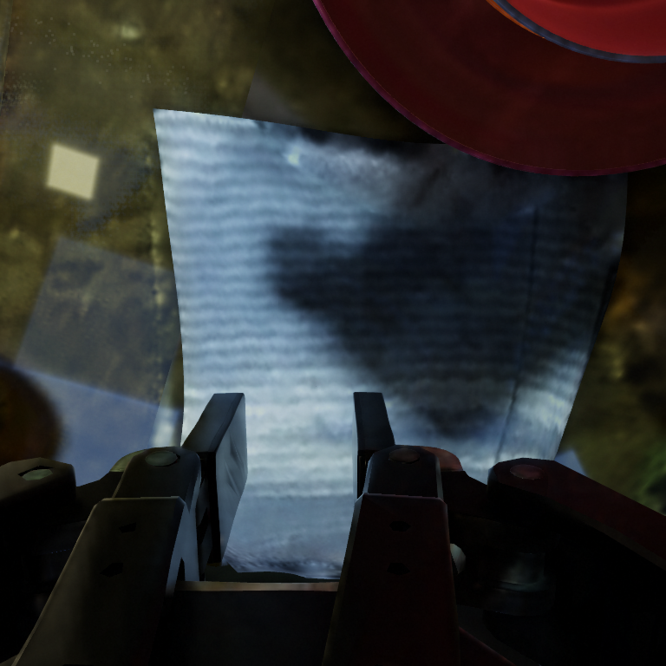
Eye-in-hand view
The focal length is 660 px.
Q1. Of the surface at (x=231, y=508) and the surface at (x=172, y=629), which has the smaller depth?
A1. the surface at (x=172, y=629)

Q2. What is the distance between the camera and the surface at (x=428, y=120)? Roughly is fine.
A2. 20 centimetres

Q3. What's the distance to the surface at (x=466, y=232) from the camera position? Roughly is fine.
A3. 24 centimetres

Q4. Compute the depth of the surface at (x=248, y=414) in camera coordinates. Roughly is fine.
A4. 27 centimetres

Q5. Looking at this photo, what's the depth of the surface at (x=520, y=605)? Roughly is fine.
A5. 10 centimetres

